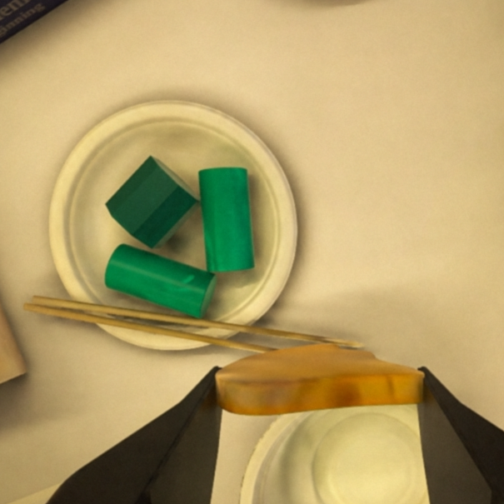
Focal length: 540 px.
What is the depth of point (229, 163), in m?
0.339
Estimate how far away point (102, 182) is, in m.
0.339
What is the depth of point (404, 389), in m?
0.171
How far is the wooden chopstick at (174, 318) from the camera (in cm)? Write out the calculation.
True size ≈ 20.4 cm
Edges: (32, 299), (364, 344)
Size in pixels = √((364 - 32)² + (344 - 299)²) = 335 px
Distance from the camera = focal length · true size / size in pixels = 540 · 20.4 / 335 = 32.9 cm
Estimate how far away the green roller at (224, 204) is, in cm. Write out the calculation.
True size ≈ 5.9 cm
Edges: (222, 167), (230, 270)
Size in pixels = √((230 - 222)² + (270 - 167)²) = 103 px
Distance from the camera = focal length · true size / size in pixels = 540 · 5.9 / 103 = 30.9 cm
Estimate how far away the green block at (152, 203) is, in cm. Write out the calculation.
True size ≈ 4.0 cm
Edges: (127, 179), (178, 228)
Size in pixels = √((178 - 127)² + (228 - 179)²) = 71 px
Distance from the camera = focal length · true size / size in pixels = 540 · 4.0 / 71 = 30.4 cm
